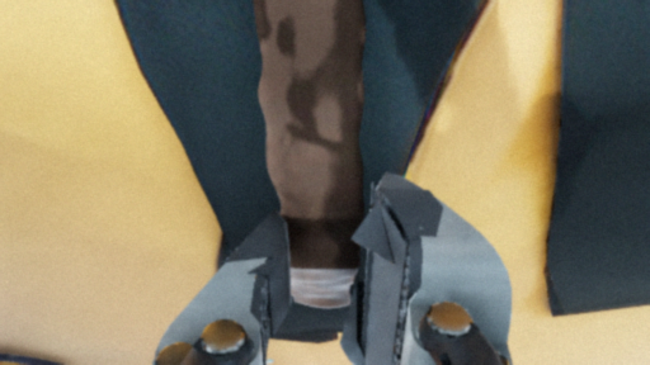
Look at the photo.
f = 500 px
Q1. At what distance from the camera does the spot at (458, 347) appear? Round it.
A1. about 0.08m

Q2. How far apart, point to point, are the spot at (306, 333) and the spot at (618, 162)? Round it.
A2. about 0.17m

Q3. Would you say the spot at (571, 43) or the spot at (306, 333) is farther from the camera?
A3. the spot at (306, 333)

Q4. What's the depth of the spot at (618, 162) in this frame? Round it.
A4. about 0.18m

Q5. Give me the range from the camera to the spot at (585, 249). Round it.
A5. about 0.22m

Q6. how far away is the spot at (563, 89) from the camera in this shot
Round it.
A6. about 0.16m

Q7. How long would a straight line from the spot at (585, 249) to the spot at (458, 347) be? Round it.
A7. about 0.16m

